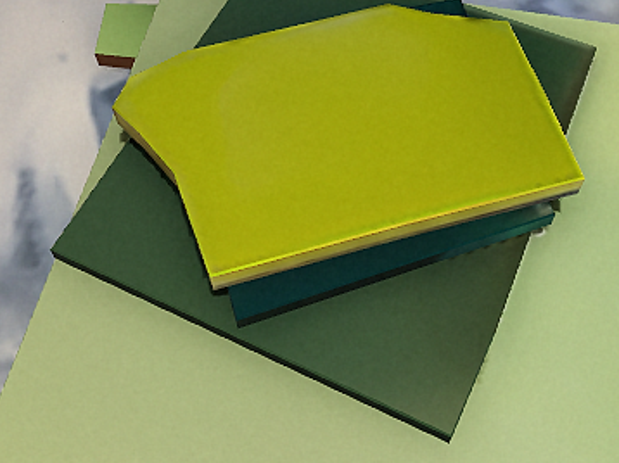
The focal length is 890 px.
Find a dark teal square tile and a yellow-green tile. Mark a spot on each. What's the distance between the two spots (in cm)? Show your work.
Dark teal square tile: pixel (299, 280), depth: about 13.7 cm
Yellow-green tile: pixel (239, 145), depth: about 14.2 cm
Offset in the image plane: about 2.3 cm
Depth offset = 14.2 - 13.7 = 0.5 cm
Straight-line distance = sqrt(offset in the image plane^2 + depth offset^2) = sqrt(2.3^2 + 0.5^2) = 2.4 cm
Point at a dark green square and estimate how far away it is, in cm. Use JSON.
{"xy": [393, 361], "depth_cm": 13.5}
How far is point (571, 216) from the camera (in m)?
0.15
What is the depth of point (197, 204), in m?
0.14
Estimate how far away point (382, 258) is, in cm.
13.9
